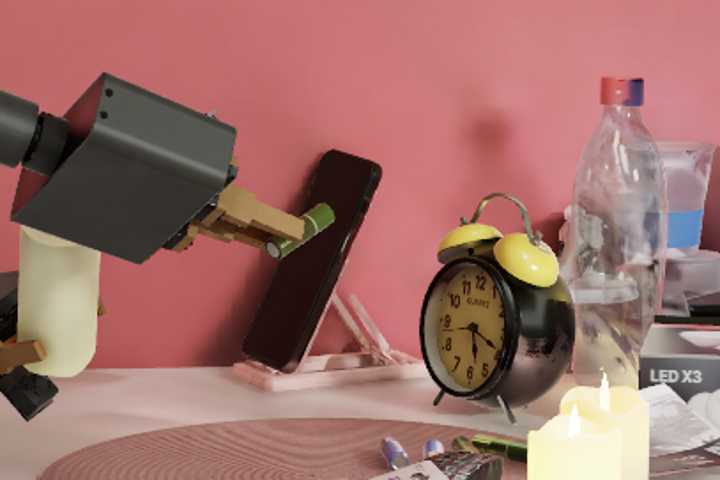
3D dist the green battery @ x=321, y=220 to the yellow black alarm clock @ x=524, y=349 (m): 0.4
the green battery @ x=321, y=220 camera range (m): 2.0
